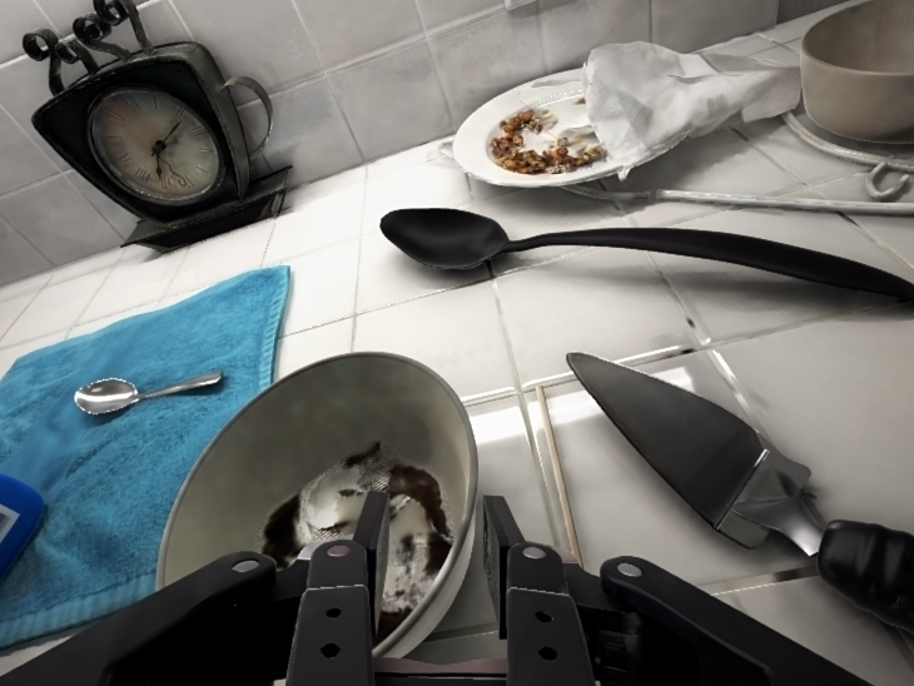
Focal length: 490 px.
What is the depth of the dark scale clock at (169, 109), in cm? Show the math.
True span ~ 18.5 cm
Edges: (80, 175), (222, 72)
Span in the image = sqrt((222 - 80)**2 + (175 - 72)**2) = 175 px
Distance = focal length * true span / span in the image = 490 * 18.5 / 175 = 51.8 cm
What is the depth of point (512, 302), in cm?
34.5
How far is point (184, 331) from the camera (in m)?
0.444
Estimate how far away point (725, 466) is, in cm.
21.5
